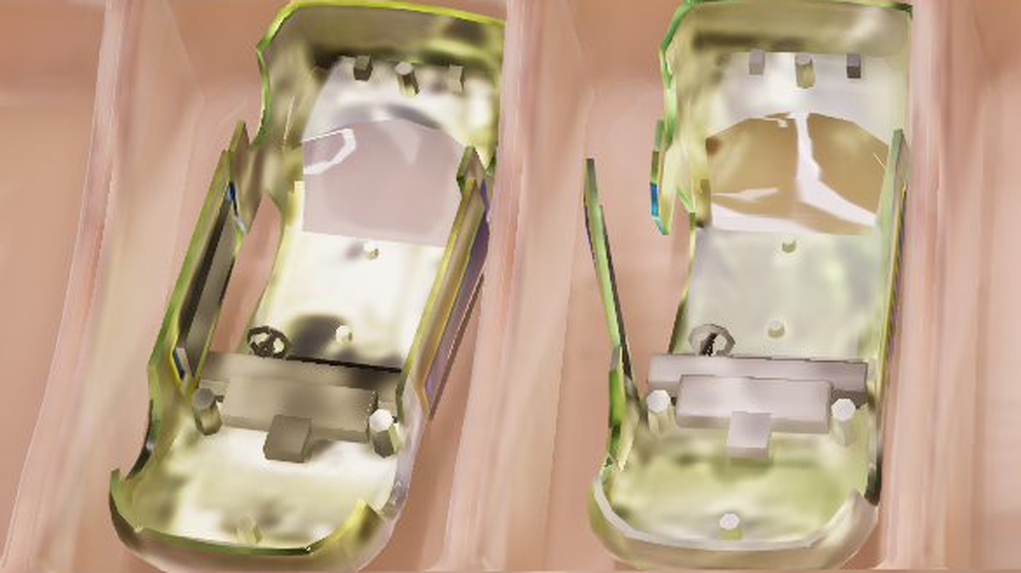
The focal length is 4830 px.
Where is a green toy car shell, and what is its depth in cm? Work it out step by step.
Position in the image: (392, 229)
Opposite edges: (188, 246), (461, 339)
Apparent span = √((461 − 188)² + (339 − 246)²) = 288 px
Real span ≈ 5.4 cm
Distance from the camera = focal length × real span ÷ apparent span = 4830 × 5.4 ÷ 288 = 90.6 cm
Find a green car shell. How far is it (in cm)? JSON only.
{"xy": [791, 229], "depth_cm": 93.7}
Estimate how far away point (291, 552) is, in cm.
86.3
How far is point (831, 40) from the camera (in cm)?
94.6
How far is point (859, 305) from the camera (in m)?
0.92
